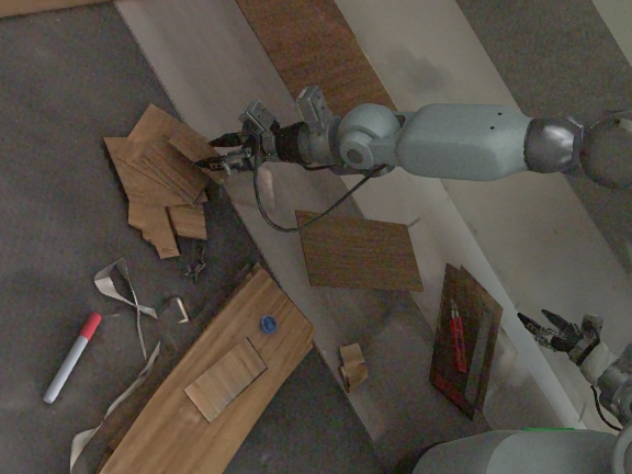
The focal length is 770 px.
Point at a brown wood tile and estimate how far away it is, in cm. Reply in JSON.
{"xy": [383, 257], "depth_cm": 160.5}
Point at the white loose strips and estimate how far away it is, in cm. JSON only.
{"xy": [103, 283], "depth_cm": 114.5}
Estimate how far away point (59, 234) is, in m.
1.15
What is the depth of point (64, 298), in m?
1.12
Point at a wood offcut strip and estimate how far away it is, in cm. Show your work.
Location: (226, 383)
Endpoints: (214, 363), (240, 394)
Size in the image = sqrt((240 - 214)**2 + (394 - 363)**2) = 40 px
Physical size ~ 6.4 cm
Depth = focal length * physical size / size in the image = 770 * 6.4 / 40 = 123.2 cm
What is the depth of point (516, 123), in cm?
101.5
